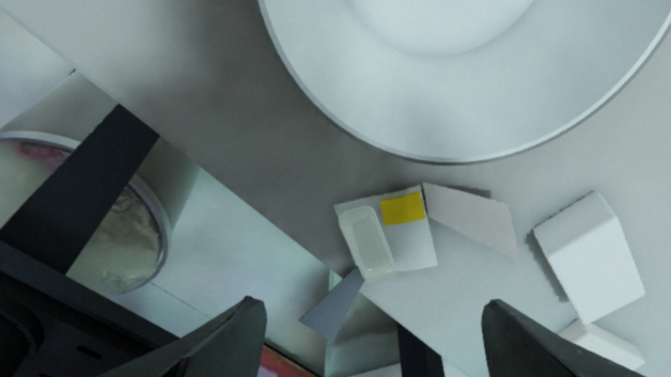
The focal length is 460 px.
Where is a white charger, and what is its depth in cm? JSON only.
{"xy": [590, 256], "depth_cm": 23.4}
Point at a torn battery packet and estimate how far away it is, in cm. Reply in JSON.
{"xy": [395, 226], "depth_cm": 24.1}
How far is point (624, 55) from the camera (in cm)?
14.4
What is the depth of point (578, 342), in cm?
29.4
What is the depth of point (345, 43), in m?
0.17
